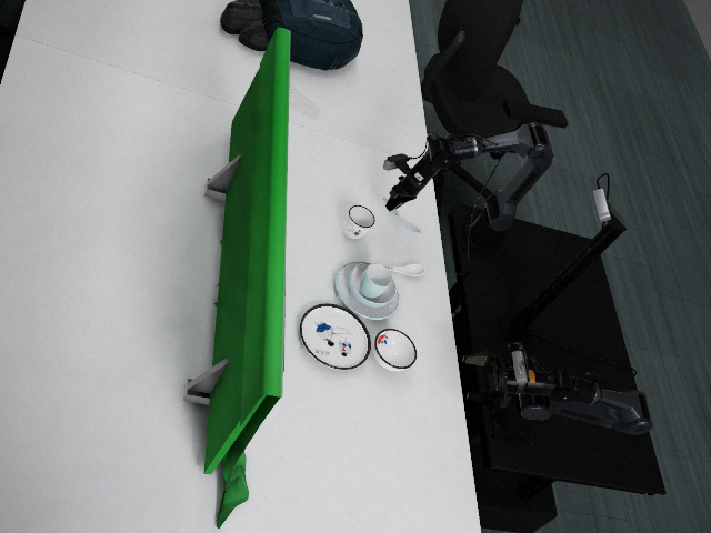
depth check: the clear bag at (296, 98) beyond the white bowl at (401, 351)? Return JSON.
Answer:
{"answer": true}
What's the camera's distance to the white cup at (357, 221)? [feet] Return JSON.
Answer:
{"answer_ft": 8.0}
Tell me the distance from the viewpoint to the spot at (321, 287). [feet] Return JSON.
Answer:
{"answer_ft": 7.5}
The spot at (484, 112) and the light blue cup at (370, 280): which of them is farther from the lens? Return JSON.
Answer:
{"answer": "spot at (484, 112)"}
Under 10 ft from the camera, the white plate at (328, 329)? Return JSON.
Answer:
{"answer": true}
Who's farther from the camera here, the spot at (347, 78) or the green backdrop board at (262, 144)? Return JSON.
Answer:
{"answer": "spot at (347, 78)"}
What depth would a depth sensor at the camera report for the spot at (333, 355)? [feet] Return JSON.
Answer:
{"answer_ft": 7.1}
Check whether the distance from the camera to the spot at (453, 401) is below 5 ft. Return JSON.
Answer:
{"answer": false}
